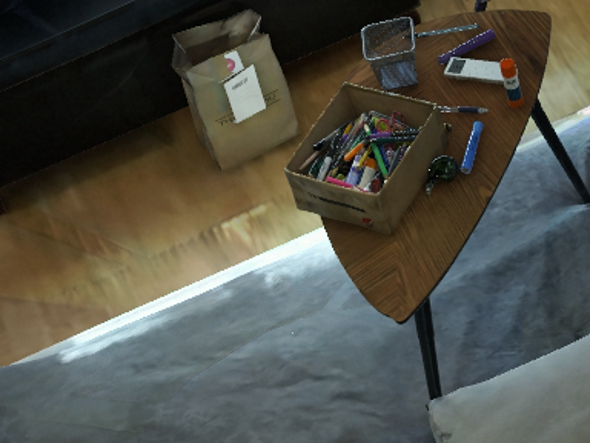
Q1. Guess how far the paper bag at (237,85) is from the lens. I need it in meters. Return JSON.
A1. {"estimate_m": 5.66}

Q2. Would you say the grey mesh pen cup at (392,69) sits under 8m away from the camera? Return JSON.
A2. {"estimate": true}

Q3. Can you estimate how far the surface at (120,6) is from the glue stick at (513,85) (meters)? Return JSON.
A3. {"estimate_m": 1.53}

Q4. What's farther from the viewpoint: the cardboard box at (340,200) or the surface at (120,6)? Return JSON.
A4. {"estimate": "surface at (120,6)"}

Q5. The dark disc at (438,173) is how far from the camera (meters)? Return JSON.
A5. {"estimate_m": 4.38}

